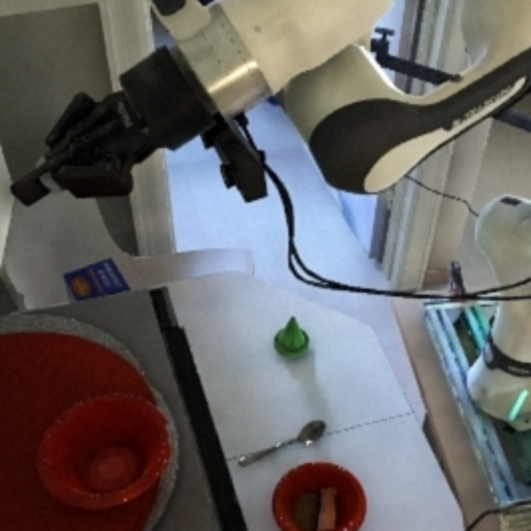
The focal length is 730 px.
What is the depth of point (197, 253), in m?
1.983
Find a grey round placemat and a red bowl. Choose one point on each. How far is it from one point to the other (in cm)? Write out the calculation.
Grey round placemat: at (17, 325), depth ~ 101.4 cm
Red bowl: at (89, 435), depth ~ 87.7 cm
Gap across the image ~ 19.7 cm
Depth gap = 101.4 - 87.7 = 13.7 cm
Total distance = sqrt(gap across the image**2 + depth gap**2) = sqrt(19.7**2 + 13.7**2) = 24.0 cm
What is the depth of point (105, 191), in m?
0.586
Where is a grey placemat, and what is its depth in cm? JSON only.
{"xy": [161, 499], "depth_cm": 85.5}
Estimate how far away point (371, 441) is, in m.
1.297
